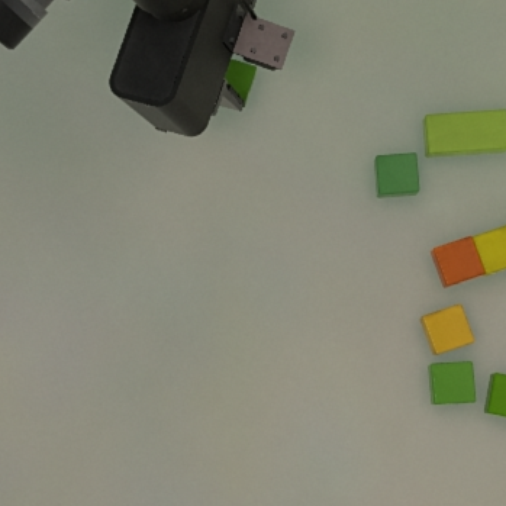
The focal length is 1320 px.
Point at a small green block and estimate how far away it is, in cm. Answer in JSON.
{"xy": [457, 376], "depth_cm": 92.3}
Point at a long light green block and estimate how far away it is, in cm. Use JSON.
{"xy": [458, 126], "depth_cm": 94.3}
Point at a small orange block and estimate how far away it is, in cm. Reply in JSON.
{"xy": [458, 260], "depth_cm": 93.2}
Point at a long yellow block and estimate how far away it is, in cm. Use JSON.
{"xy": [505, 244], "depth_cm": 92.9}
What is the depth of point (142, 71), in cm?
81.0
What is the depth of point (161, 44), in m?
0.809
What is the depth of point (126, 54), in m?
0.816
